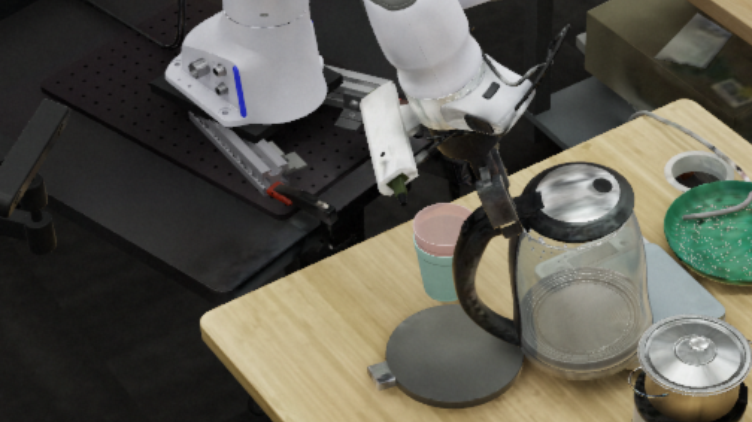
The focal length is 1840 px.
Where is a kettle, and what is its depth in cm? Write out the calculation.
Location: (585, 273)
Edge pixels: (531, 179), (572, 380)
Size in pixels = sqrt((572 - 531)^2 + (380 - 179)^2) = 205 px
Actual size ≈ 24.0 cm
Depth = focal length * actual size / size in pixels = 1840 * 24.0 / 205 = 215.4 cm
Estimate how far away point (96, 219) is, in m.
2.33
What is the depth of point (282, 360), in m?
2.12
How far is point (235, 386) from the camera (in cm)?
310.0
